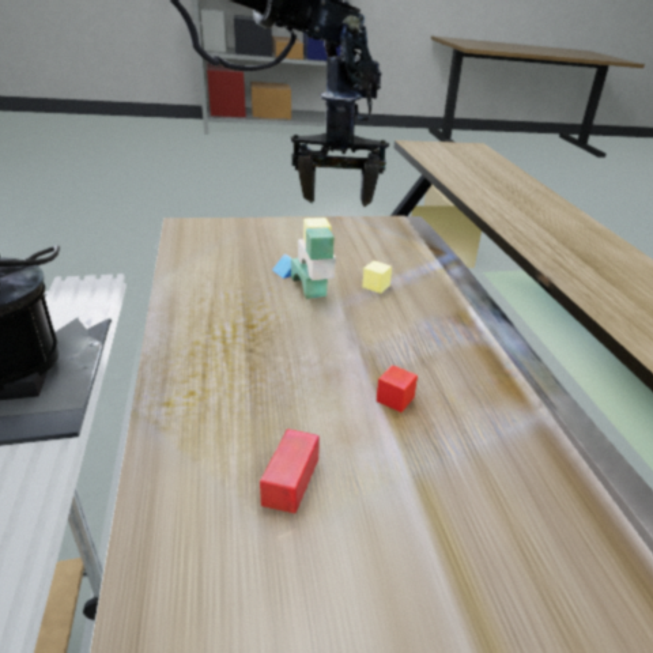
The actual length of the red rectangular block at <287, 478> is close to 6.6 cm.
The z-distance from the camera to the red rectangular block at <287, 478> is 41.8 cm.
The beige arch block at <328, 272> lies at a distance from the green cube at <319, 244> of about 4.5 cm.
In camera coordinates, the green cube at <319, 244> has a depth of 66.0 cm.
